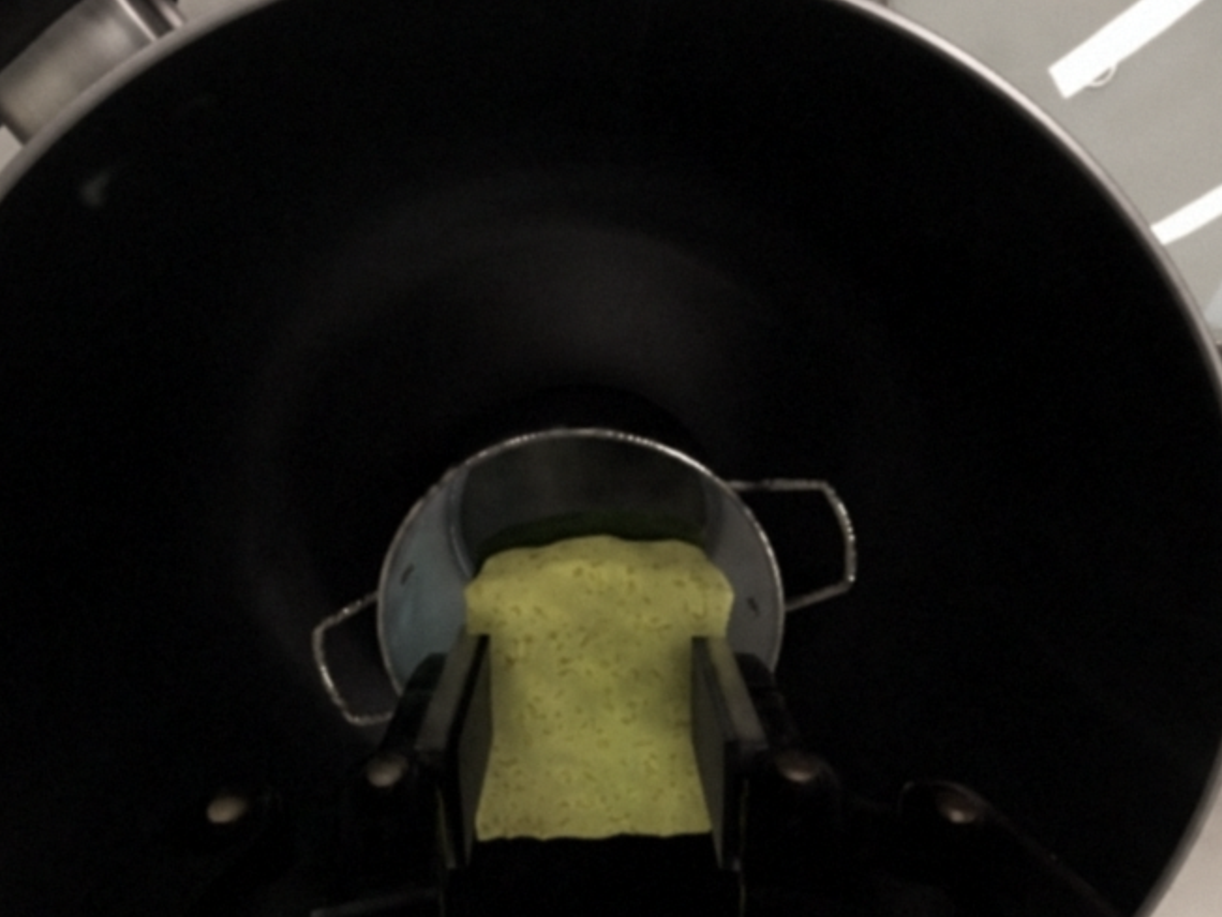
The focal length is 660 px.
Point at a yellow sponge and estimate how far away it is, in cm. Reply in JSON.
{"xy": [555, 668], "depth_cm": 12.5}
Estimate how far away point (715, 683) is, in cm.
10.9
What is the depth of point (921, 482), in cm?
20.5
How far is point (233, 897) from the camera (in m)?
0.076
